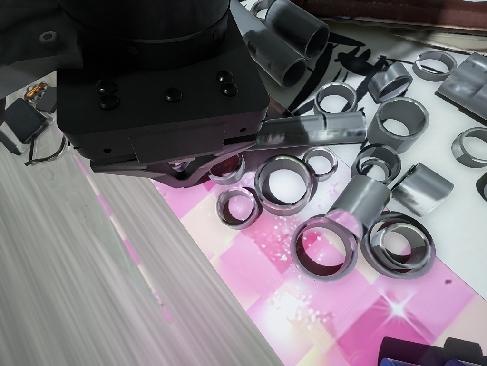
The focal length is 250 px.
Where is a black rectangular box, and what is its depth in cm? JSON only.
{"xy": [24, 125], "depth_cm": 61.9}
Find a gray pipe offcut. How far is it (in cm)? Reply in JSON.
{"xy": [362, 211], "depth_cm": 12.9}
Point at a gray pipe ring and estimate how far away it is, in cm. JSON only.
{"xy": [421, 251], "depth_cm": 12.8}
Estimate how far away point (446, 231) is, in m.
0.14
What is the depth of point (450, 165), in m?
0.15
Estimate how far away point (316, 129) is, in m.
0.15
